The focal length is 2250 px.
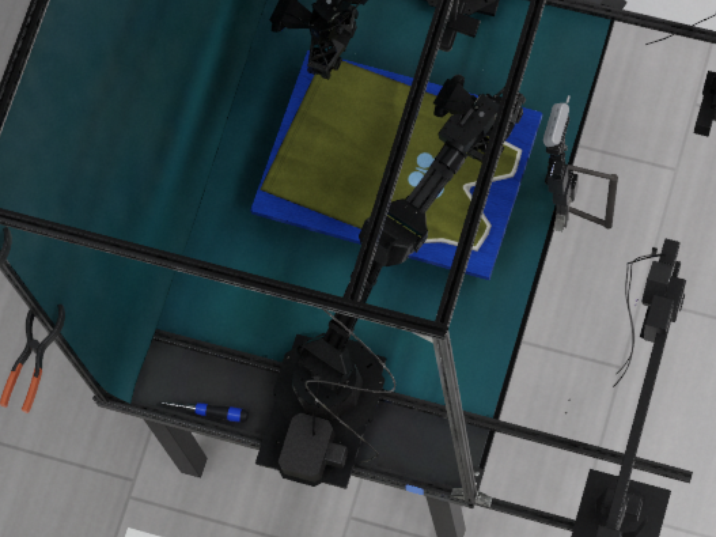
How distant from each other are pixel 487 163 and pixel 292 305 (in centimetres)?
118.2

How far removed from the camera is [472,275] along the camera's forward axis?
439.0cm

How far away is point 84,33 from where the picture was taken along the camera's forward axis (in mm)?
3716

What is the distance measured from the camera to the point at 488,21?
4.620 m

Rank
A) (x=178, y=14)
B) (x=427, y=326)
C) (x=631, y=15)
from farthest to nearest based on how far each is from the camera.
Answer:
(x=631, y=15)
(x=178, y=14)
(x=427, y=326)

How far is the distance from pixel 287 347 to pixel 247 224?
271 millimetres

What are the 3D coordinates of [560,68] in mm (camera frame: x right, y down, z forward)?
(411, -406, 4572)

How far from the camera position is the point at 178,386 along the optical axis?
4429 millimetres

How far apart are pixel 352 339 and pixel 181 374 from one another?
344 mm

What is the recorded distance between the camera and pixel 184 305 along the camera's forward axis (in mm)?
4481

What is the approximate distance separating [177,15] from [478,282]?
795 mm

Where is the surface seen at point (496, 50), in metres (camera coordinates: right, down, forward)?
(0.283, -0.444, 4.597)

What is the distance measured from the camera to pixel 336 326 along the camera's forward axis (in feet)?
13.746

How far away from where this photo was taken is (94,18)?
3.744 metres

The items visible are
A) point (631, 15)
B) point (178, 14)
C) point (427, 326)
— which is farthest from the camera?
point (631, 15)

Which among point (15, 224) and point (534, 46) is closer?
point (15, 224)

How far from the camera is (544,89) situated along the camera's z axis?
14.962 feet

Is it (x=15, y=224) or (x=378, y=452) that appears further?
(x=378, y=452)

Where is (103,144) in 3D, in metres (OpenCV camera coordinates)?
(-0.446, -0.217, 3.966)

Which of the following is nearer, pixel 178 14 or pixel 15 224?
pixel 15 224

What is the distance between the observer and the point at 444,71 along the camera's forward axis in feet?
15.068

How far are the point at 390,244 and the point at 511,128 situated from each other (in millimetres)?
395

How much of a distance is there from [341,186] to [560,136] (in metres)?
0.488
